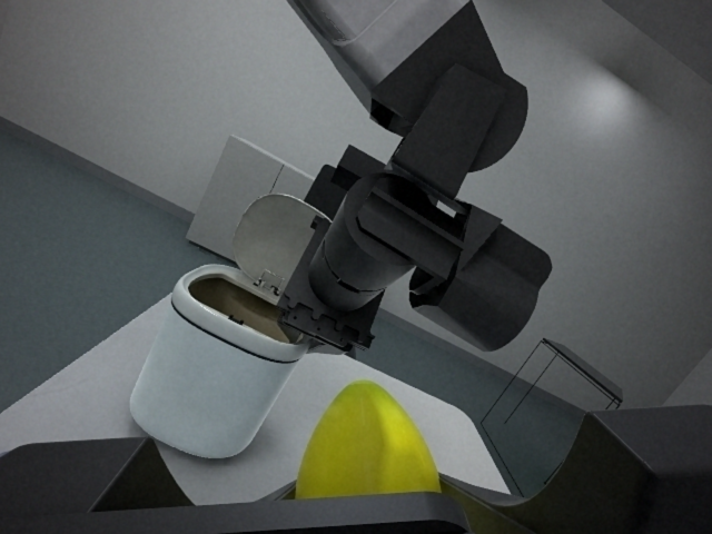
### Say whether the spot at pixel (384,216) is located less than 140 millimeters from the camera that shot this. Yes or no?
no

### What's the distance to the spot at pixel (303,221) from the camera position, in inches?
14.1 inches

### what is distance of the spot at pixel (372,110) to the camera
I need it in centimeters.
20.6 centimeters

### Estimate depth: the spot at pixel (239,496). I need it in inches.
12.0 inches

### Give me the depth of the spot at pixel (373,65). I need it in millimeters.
158 millimeters

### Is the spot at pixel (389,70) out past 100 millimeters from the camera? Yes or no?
yes

